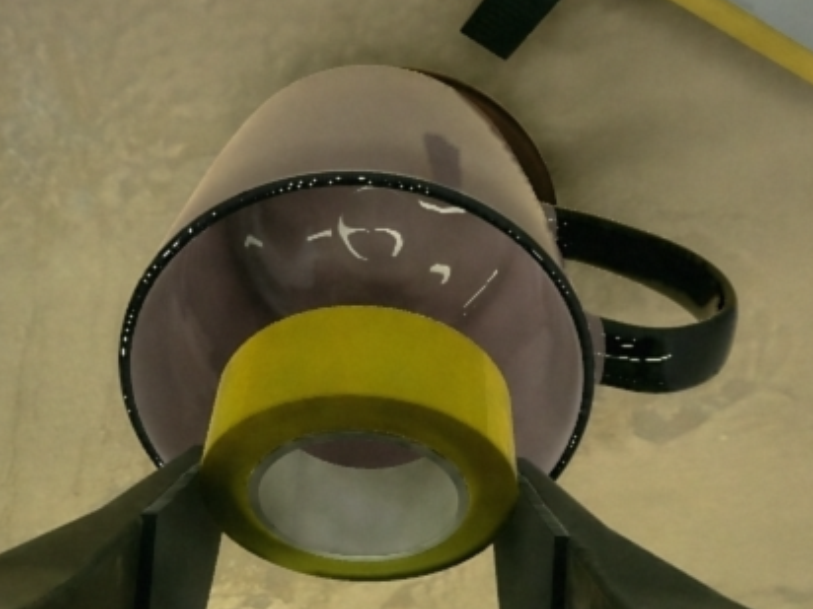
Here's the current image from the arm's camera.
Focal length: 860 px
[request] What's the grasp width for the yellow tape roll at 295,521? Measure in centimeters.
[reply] 4.3
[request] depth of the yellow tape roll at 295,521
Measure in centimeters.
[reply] 13.6
